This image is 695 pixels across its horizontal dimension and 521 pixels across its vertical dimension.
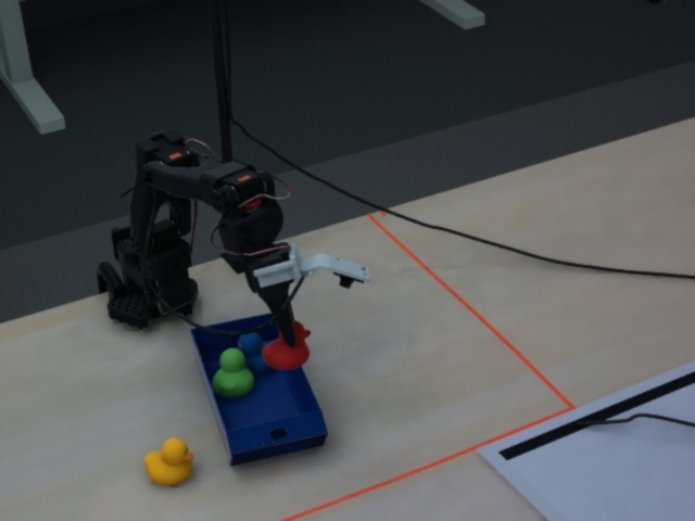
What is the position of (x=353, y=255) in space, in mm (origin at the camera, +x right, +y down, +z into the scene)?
(7, -6, 1816)

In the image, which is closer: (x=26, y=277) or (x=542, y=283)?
(x=542, y=283)

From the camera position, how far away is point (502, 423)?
150.9 cm

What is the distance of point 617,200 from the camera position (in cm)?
189.6

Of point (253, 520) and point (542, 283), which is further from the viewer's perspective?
point (542, 283)

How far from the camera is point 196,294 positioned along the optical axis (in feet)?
5.676

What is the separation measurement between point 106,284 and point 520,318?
0.506 meters

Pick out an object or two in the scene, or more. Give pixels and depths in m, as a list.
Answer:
- green duck [232, 363]: 1.565 m
- yellow duck [161, 465]: 1.451 m
- red duck [292, 355]: 1.477 m

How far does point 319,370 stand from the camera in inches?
63.34

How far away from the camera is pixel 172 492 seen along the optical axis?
1446 millimetres

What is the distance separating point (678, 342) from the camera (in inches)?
63.59

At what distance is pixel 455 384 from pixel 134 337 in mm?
386

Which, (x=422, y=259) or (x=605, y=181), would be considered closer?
(x=422, y=259)

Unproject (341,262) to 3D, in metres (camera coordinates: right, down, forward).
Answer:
(-0.006, 0.002, 1.476)

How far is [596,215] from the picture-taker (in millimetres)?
1866

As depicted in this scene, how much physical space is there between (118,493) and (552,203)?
73.7 cm

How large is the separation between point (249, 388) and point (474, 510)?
1.000 ft

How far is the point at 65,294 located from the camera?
10.429 feet
